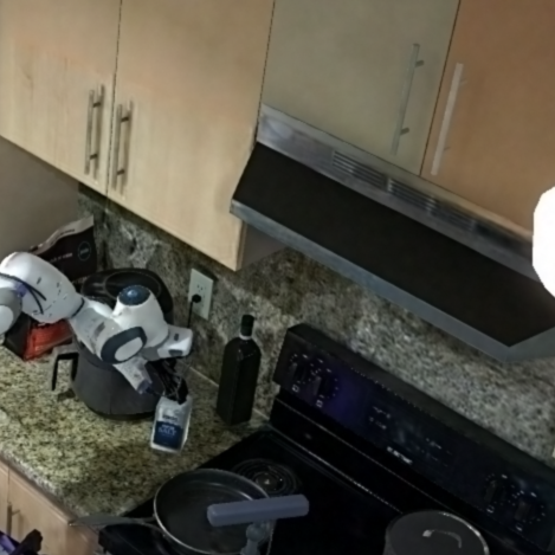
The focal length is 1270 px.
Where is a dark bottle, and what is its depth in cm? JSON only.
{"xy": [237, 350], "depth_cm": 311.8}
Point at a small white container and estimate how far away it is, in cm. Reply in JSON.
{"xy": [167, 420], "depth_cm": 303.7}
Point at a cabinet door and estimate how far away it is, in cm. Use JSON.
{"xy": [63, 44], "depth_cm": 287.1}
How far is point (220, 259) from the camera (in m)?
2.753
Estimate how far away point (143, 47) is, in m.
2.687
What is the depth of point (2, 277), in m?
2.538
